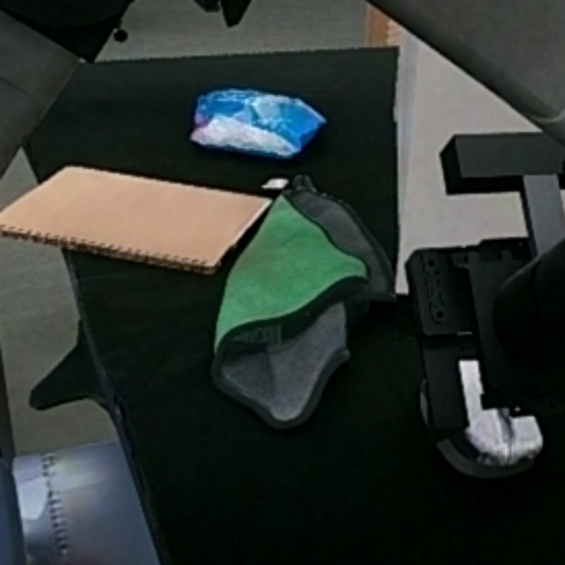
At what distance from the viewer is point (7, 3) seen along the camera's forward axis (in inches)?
11.97

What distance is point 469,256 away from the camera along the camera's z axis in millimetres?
520

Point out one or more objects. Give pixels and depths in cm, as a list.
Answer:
- spiral notebook (89, 196): 89.9 cm
- blue tissue pack (244, 128): 101.5 cm

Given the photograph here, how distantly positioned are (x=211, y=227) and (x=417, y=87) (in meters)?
0.285

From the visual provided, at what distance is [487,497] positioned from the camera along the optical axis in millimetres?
557

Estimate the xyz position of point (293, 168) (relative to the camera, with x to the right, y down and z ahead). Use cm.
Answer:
(1.3, -11.8, 99.8)

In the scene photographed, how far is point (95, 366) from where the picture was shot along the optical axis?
0.705 meters

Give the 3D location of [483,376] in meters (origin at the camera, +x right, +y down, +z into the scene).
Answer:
(0.108, 0.050, 0.506)

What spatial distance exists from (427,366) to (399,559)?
0.345 ft

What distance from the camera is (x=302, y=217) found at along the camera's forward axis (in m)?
0.837

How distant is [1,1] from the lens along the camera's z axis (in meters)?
0.303

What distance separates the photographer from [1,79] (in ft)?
1.083

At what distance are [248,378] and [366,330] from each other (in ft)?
0.365

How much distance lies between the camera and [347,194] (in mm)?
941
